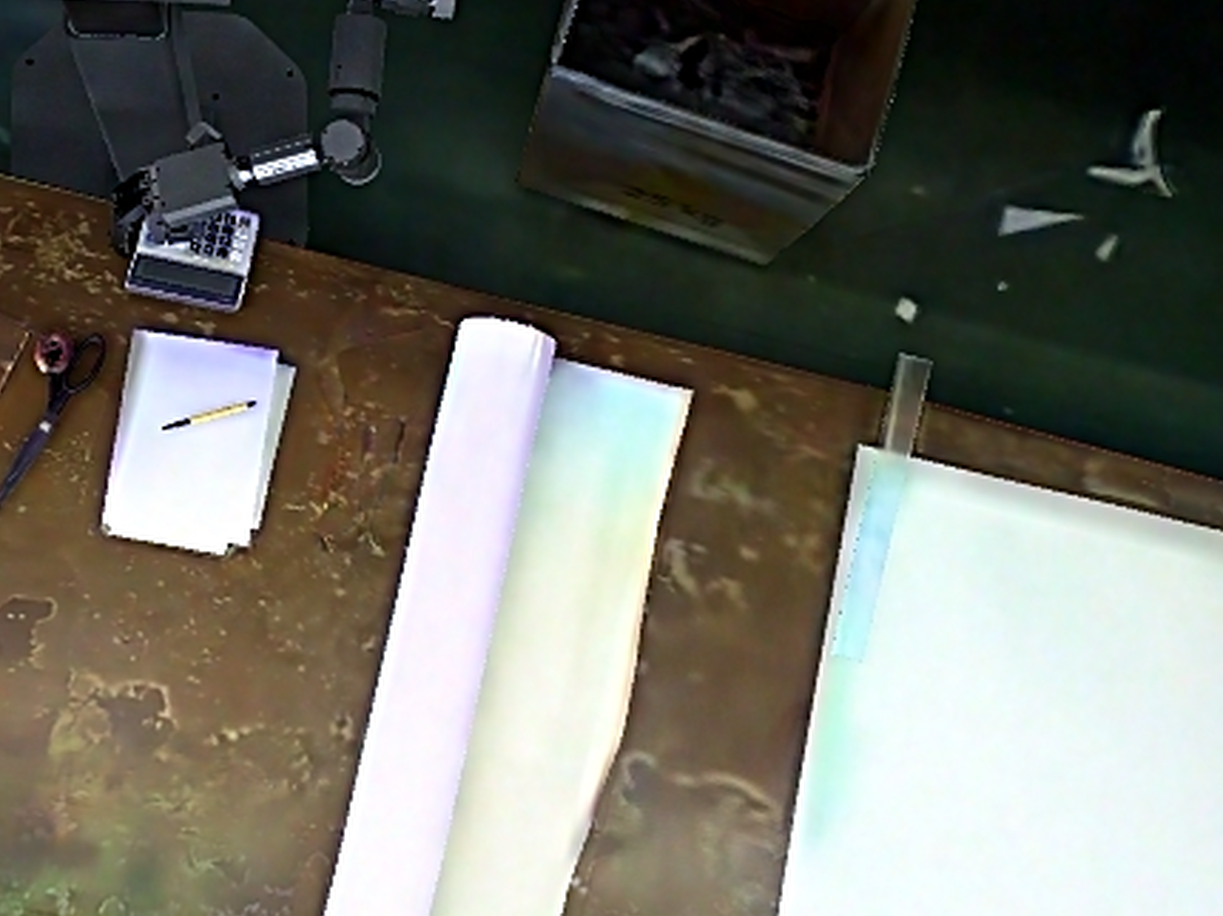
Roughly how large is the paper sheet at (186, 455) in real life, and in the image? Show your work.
True size ≈ 28.5 cm
Edges: (175, 534), (204, 341)
Apparent size = √((204 - 175)² + (534 - 341)²) = 195 px
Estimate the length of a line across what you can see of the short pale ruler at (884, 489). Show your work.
True size ≈ 49.9 cm
Edges: (846, 656), (915, 357)
Apparent size = √((915 - 846)² + (656 - 357)²) = 307 px
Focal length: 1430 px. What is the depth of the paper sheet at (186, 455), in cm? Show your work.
Distance from the camera = focal length · true size / apparent size = 1430 · 28.5 / 195 = 209.0 cm
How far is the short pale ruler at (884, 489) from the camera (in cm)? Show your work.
Distance from the camera = focal length · true size / apparent size = 1430 · 49.9 / 307 = 232.4 cm
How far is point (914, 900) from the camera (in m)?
2.20
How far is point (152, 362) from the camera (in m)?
2.09
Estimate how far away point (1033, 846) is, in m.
2.25
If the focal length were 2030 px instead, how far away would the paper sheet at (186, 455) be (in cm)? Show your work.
Distance from the camera = focal length · true size / apparent size = 2030 · 28.5 / 195 = 296.7 cm
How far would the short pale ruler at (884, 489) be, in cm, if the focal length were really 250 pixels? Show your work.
Distance from the camera = focal length · true size / apparent size = 250 · 49.9 / 307 = 40.6 cm
